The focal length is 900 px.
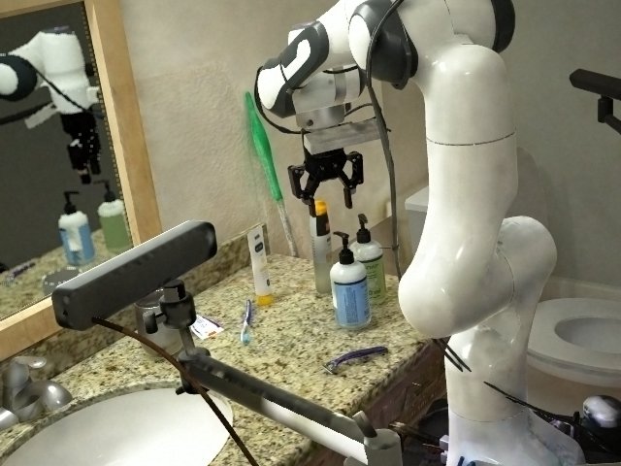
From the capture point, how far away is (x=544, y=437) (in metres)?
1.242

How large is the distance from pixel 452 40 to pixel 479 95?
0.089 m

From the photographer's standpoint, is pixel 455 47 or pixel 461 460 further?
pixel 461 460

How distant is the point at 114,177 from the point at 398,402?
0.686 metres

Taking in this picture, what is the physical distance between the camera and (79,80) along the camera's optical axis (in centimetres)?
164.7

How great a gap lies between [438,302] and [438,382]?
69.3cm

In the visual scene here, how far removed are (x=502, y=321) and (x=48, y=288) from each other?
2.813ft

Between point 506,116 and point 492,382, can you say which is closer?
point 506,116

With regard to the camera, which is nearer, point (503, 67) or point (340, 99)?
point (503, 67)

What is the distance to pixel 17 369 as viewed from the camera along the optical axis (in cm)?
150.8

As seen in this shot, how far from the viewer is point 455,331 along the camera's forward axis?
3.695 feet

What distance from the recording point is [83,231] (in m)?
1.699

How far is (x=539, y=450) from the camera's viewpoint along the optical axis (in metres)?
1.224

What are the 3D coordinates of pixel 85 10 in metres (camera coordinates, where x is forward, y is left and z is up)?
(1.640, 0.407, 0.404)

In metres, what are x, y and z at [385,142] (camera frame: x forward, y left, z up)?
(1.107, -0.092, 0.111)

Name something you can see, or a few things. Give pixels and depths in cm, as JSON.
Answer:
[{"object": "silver faucet", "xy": [52, 393], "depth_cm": 146.0}, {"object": "orange-capped bottle", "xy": [323, 248], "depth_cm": 183.4}, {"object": "purple razor", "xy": [378, 349], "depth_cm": 160.2}, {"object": "blue soap bottle", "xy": [343, 291], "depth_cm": 166.8}]

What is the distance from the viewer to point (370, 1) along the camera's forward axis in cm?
111.4

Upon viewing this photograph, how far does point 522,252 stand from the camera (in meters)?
1.174
